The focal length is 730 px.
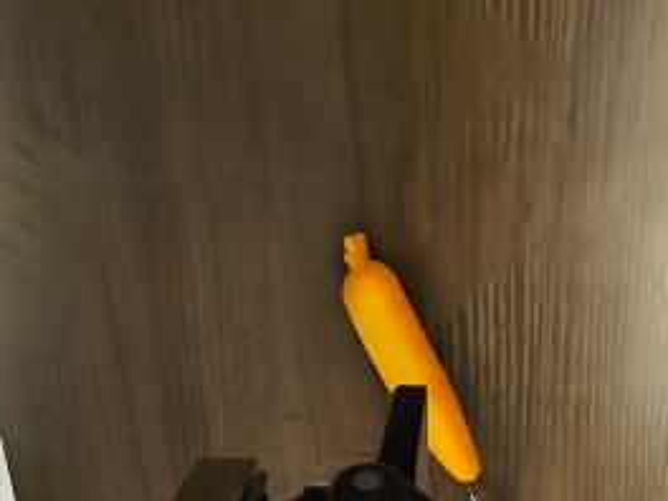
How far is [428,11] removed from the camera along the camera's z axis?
23.5 centimetres

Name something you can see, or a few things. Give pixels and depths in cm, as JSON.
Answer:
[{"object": "orange handled fork", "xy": [390, 335], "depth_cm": 24.4}]

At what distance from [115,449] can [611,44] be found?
0.239 m

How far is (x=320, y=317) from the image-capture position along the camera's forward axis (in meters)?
0.270

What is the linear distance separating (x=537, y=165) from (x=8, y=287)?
0.651ft

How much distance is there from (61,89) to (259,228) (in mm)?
79

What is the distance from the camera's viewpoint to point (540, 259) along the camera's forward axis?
0.812ft

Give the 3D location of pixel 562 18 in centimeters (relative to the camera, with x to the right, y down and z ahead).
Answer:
(7.2, -7.3, 22.7)

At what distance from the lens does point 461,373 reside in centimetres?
26.4

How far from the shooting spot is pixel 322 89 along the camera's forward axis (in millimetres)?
248

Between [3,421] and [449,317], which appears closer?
[449,317]

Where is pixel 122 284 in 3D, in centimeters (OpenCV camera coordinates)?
(-7.6, 1.3, 28.2)

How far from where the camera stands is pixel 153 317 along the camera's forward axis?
28.3cm

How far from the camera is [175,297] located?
279 millimetres

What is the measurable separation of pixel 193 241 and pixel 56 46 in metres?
0.076

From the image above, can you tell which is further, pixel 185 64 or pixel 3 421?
pixel 3 421

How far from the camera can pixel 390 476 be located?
11.3cm

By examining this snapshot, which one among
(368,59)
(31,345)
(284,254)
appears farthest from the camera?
(31,345)
